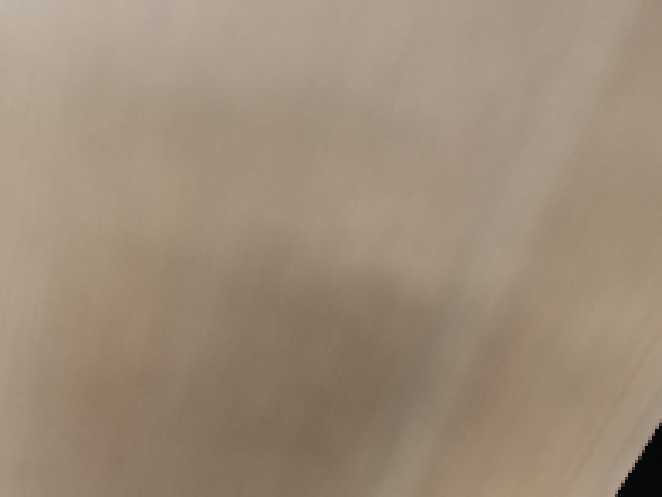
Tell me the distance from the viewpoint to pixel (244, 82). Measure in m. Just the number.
0.200

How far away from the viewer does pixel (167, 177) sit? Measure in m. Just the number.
0.207

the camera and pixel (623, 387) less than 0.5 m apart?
yes

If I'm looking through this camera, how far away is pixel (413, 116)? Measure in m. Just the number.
0.210

